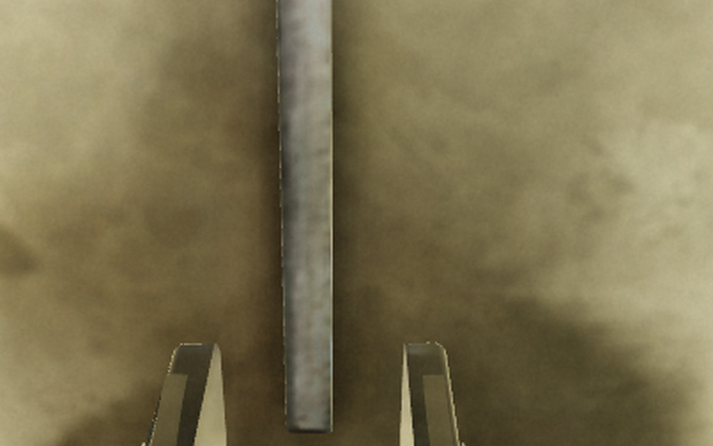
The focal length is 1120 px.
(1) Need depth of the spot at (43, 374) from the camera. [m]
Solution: 0.215
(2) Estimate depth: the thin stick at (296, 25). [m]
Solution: 0.183
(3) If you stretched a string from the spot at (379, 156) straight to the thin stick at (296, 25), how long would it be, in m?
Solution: 0.029
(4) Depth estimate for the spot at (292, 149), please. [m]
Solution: 0.191
